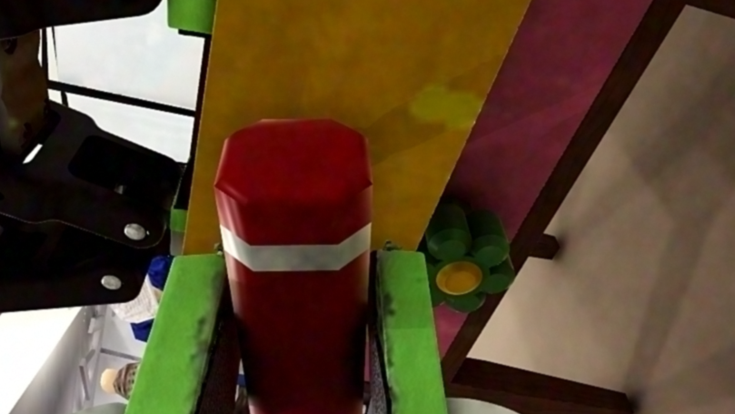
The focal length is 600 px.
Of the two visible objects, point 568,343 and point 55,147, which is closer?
point 55,147

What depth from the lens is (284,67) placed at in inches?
4.31

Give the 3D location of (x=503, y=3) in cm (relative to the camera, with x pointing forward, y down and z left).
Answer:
(10.5, -3.5, -2.3)

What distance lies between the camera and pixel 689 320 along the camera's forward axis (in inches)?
11.38

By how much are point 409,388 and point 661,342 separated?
0.276 m

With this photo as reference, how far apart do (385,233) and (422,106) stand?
3.2 cm

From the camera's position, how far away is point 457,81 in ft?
0.370

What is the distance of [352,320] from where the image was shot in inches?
3.08

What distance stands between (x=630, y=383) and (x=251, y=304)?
29.8 centimetres

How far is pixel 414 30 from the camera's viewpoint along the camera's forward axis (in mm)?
107

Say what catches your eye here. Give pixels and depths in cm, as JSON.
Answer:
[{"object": "red knob", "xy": [280, 181], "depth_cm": 6.5}]

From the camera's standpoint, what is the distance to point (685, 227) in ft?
1.001

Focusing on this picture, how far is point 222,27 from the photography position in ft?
0.342

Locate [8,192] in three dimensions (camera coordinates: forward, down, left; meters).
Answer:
(0.128, -0.003, 0.079)

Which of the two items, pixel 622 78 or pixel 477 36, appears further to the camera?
pixel 622 78

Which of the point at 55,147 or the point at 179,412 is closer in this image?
the point at 179,412

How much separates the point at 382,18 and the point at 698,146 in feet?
0.857

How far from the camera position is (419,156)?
0.401 ft
